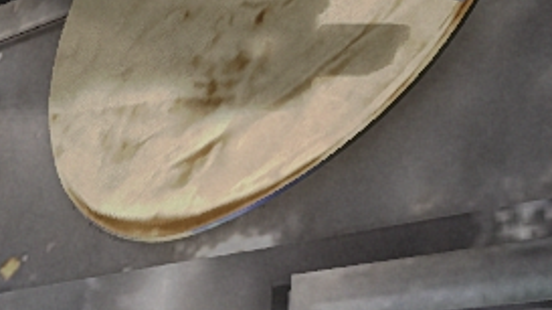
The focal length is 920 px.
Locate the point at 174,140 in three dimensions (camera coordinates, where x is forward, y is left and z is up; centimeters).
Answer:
(42.3, 4.7, 0.7)

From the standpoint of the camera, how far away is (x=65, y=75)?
0.48 metres

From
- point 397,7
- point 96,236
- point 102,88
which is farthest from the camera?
point 102,88

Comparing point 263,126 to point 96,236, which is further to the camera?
point 96,236

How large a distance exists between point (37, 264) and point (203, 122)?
11.1 cm

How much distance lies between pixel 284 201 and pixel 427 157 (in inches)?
2.43

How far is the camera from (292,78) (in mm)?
403

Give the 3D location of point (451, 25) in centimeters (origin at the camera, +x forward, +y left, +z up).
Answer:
(36.4, -6.6, 4.9)

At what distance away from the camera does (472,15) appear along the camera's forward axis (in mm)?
378

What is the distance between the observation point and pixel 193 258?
0.40 meters

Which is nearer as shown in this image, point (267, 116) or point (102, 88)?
point (267, 116)

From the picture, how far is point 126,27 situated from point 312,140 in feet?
0.46

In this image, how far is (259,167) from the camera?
391mm

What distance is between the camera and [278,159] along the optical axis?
1.273 ft

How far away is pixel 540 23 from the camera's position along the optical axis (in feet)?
1.18

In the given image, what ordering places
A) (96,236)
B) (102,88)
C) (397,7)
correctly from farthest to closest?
1. (102,88)
2. (96,236)
3. (397,7)

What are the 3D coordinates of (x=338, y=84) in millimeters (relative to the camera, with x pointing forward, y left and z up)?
(389, -25, 29)

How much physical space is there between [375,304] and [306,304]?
2.6cm

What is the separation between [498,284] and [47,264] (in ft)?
0.74

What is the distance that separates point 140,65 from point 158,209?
0.273 ft

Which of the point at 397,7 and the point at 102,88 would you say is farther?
the point at 102,88

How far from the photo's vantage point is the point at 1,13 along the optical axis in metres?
0.55

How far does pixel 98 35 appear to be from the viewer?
1.577ft
